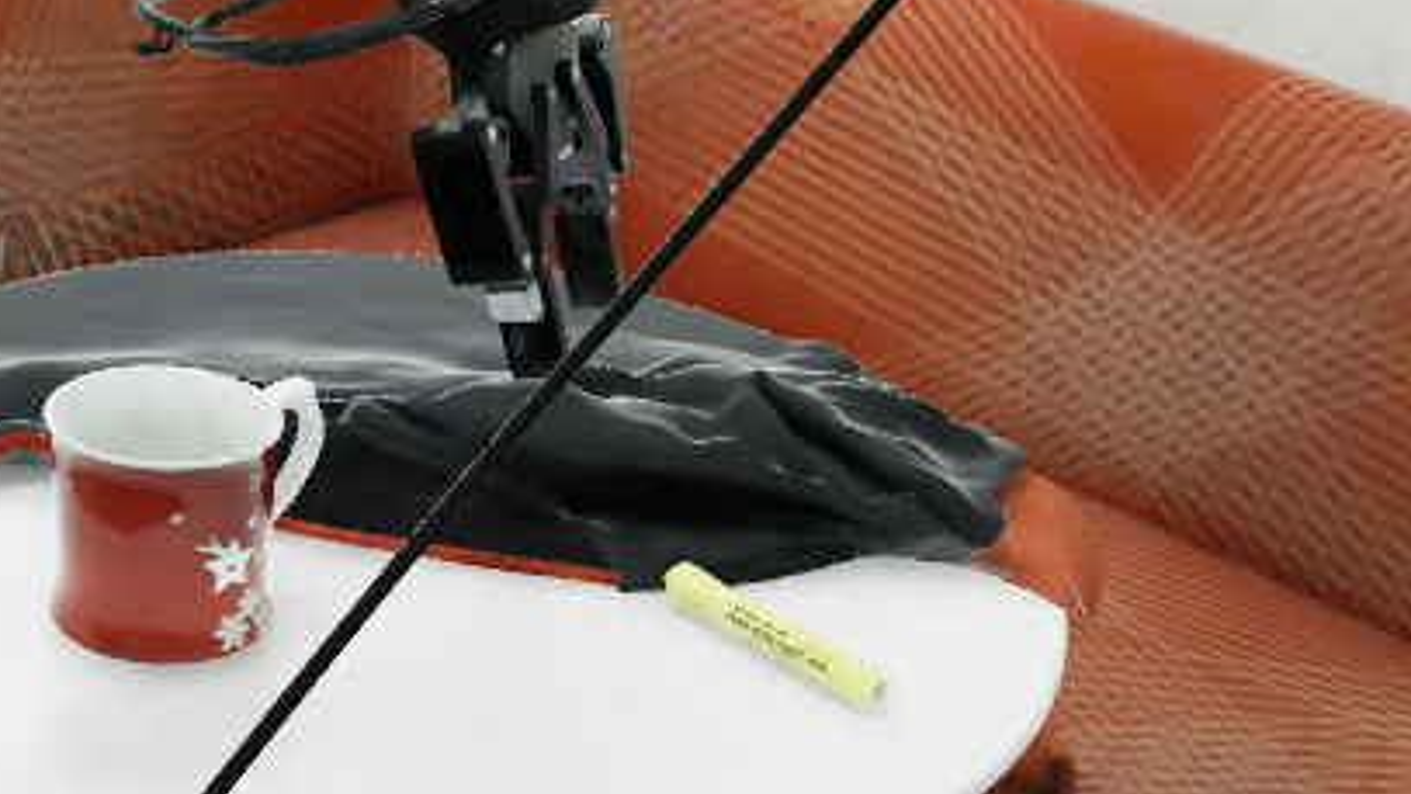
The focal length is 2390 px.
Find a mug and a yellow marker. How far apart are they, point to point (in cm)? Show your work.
Mug: at (209, 490), depth ≈ 93.5 cm
Yellow marker: at (833, 674), depth ≈ 102.3 cm
Difference in the image plane ≈ 25.5 cm
Depth difference = 102.3 − 93.5 = 8.8 cm
Distance = √(difference in the image plane² + depth difference²) = √(25.5² + 8.8²) = 27.0 cm
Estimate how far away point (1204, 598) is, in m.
1.714
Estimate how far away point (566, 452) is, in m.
1.092
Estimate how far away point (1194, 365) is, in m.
1.752
